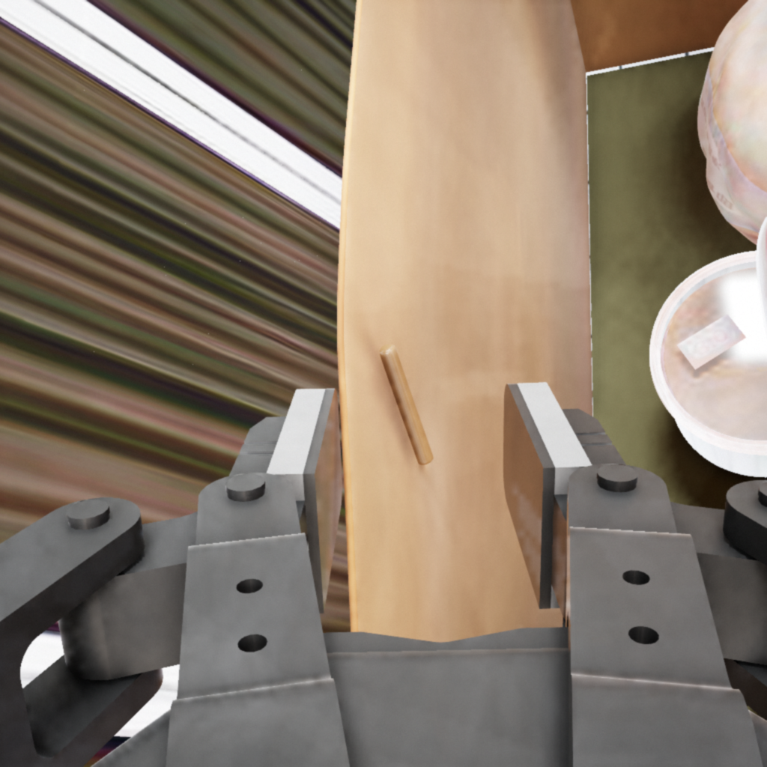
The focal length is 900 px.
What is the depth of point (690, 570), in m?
0.08
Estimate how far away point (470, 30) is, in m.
0.26
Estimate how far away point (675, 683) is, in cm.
6.9
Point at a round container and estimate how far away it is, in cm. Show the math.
Location: (708, 344)
Edges: (686, 357), (736, 325)
Apparent size = √((736 - 686)² + (357 - 325)²) = 59 px
Physical size ≈ 2.3 cm
Distance = focal length · physical size / apparent size = 900 · 2.3 / 59 = 35.1 cm
